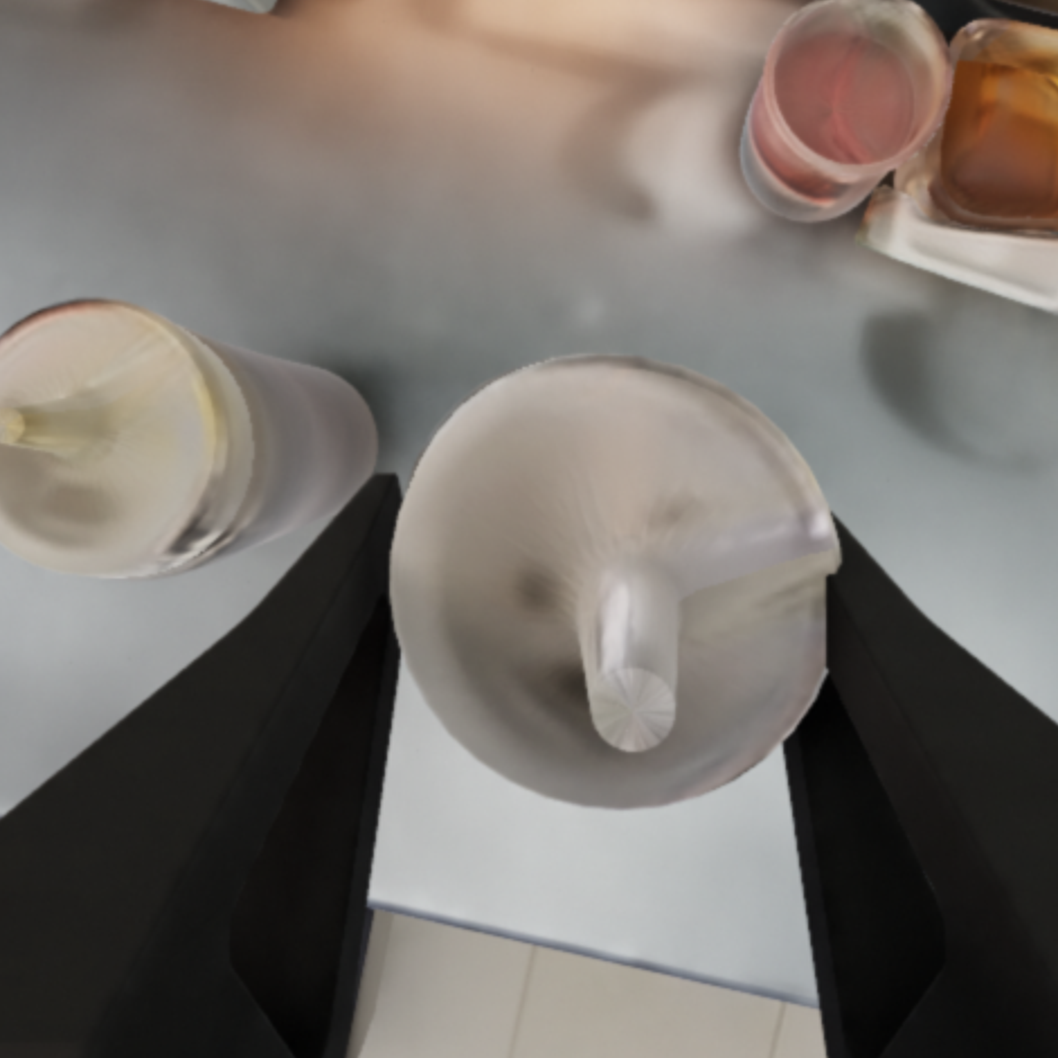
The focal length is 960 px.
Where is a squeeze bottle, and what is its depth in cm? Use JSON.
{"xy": [678, 541], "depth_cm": 9.3}
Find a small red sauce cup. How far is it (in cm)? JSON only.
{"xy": [809, 142], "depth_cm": 28.9}
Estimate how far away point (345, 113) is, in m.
0.328
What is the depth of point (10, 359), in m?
0.171
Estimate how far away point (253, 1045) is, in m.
0.076
